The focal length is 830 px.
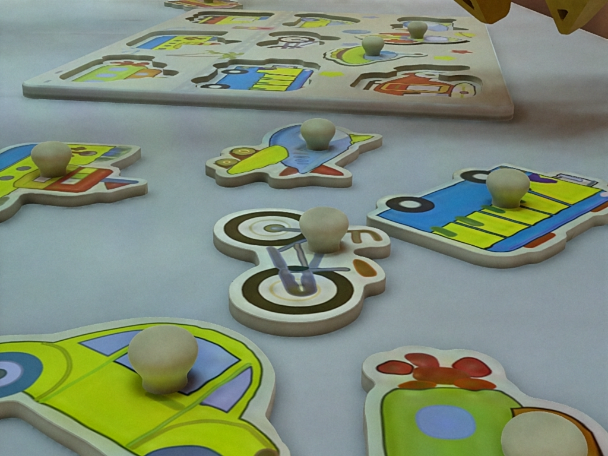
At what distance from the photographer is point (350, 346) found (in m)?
0.173

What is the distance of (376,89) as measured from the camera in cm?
39.3

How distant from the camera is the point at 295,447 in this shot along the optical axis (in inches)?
5.56

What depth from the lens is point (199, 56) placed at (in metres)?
0.453

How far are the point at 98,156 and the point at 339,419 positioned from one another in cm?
16.7

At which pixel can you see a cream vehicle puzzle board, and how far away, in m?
[456, 82], 0.411 m

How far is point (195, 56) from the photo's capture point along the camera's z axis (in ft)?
1.491

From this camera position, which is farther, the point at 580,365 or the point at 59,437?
the point at 580,365

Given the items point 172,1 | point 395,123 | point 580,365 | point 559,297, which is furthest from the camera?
point 172,1

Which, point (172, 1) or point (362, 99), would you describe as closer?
point (362, 99)

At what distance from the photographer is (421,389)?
0.152 metres

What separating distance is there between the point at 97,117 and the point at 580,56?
0.305m

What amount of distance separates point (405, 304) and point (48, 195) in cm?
11.8

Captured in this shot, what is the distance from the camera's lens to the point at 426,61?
448mm

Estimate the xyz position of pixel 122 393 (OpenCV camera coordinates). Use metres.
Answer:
(-0.032, 0.030, 0.149)

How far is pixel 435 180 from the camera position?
0.911 ft

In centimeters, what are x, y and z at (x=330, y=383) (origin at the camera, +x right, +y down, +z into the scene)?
(0.5, 3.0, 16.0)

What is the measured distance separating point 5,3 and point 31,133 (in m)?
0.453
